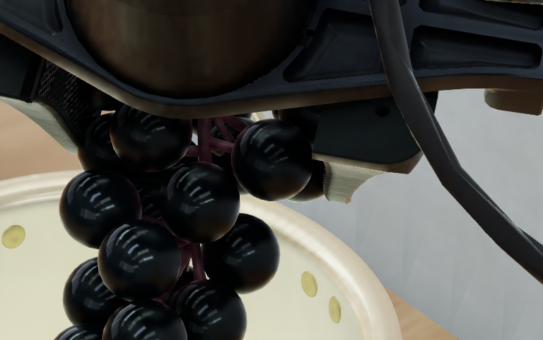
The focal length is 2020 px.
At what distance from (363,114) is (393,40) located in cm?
7.5

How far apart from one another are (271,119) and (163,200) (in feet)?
0.113

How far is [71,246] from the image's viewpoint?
0.660 m

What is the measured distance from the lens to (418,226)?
70.4 cm

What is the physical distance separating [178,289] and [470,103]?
17.8 centimetres

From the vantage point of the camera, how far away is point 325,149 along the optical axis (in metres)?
0.460

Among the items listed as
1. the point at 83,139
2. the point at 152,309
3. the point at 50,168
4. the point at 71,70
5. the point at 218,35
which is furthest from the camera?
the point at 50,168

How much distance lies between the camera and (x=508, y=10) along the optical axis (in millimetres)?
454

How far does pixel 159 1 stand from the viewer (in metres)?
0.410

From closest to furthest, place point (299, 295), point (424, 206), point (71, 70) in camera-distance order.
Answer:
point (71, 70) → point (299, 295) → point (424, 206)

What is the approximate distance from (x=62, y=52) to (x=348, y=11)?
0.064 meters

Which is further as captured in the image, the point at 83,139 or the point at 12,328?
the point at 12,328

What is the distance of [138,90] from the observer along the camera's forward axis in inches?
17.49

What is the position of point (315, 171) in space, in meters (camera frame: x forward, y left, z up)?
(0.526, -0.012, 0.000)

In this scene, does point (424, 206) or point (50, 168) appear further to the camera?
point (50, 168)

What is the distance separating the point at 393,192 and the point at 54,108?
236mm

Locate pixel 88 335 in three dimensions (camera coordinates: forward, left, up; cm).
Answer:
(49.6, 4.5, -4.1)

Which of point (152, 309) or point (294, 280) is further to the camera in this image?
point (294, 280)

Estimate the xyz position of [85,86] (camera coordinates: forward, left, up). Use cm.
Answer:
(51.3, 4.7, 2.1)

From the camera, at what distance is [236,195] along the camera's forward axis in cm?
50.1

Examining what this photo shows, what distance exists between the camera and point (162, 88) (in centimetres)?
44.1

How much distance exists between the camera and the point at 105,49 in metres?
0.439

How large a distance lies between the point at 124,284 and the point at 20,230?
0.165 metres
